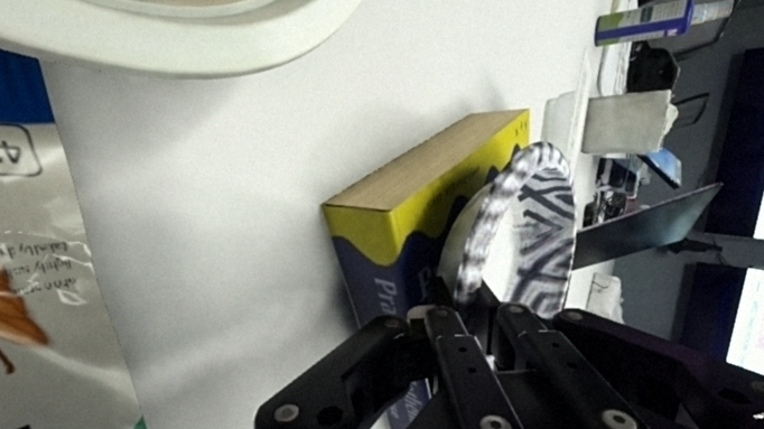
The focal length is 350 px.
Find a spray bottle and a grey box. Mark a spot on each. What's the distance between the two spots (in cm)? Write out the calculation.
Spray bottle: at (682, 15), depth ≈ 57.9 cm
Grey box: at (631, 119), depth ≈ 67.9 cm
Difference in the image plane ≈ 13.5 cm
Depth difference = 67.9 − 57.9 = 10.0 cm
Distance = √(difference in the image plane² + depth difference²) = √(13.5² + 10.0²) = 16.8 cm
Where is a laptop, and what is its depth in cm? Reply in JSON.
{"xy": [597, 245], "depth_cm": 63.9}
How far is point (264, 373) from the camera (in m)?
0.16
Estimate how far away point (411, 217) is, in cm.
16.1
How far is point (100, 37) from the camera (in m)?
0.05
